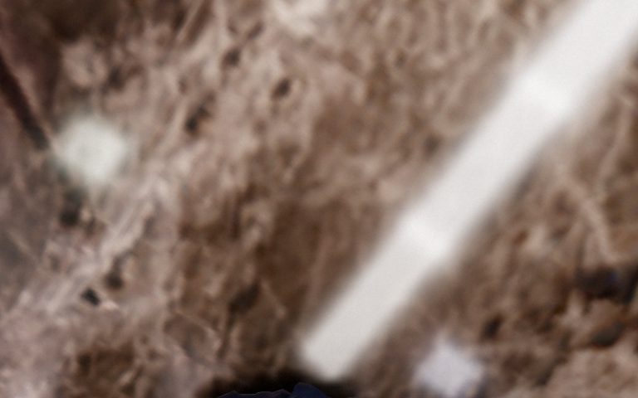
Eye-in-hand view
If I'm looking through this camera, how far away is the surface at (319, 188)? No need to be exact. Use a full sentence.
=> Seen from the camera, the surface at (319, 188) lies at a depth of 8 centimeters.
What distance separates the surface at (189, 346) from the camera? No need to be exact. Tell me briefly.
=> The depth at the surface at (189, 346) is 8 centimeters.
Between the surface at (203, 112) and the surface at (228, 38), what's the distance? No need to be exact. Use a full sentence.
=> In the real scene, the surface at (203, 112) and the surface at (228, 38) are separated by 1 centimeter, point to point.
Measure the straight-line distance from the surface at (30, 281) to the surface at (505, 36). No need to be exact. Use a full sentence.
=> The distance of the surface at (30, 281) from the surface at (505, 36) is about 6 centimeters.
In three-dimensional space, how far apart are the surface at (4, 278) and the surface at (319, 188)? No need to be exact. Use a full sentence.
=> The Euclidean distance from the surface at (4, 278) to the surface at (319, 188) measures 4 centimeters.
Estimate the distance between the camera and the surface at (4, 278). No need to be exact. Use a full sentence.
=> From where the picture was taken, the surface at (4, 278) is about 8 centimeters away.
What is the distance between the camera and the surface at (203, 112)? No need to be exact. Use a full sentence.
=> As far as I can tell, the surface at (203, 112) is 7 centimeters from the camera.
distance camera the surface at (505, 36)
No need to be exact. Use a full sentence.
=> The range from the camera to the surface at (505, 36) is 7 centimeters.
